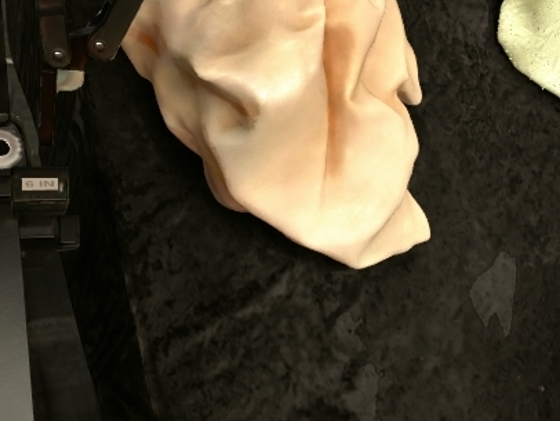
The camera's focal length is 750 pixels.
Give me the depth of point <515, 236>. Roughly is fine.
50 cm
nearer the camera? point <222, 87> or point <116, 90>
point <222, 87>
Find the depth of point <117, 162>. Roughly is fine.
43 cm
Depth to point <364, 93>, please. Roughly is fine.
42 cm
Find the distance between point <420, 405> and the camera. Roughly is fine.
45 cm
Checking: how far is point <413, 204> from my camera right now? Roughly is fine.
46 cm
